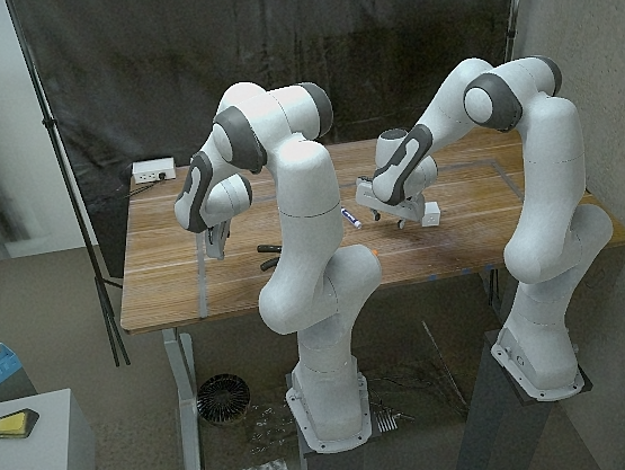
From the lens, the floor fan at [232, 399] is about 2.26 meters away.
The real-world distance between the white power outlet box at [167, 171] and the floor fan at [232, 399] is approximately 0.91 meters.
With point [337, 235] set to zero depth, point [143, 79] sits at 0.80 meters.
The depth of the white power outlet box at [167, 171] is 2.00 meters.
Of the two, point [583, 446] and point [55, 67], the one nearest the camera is point [55, 67].
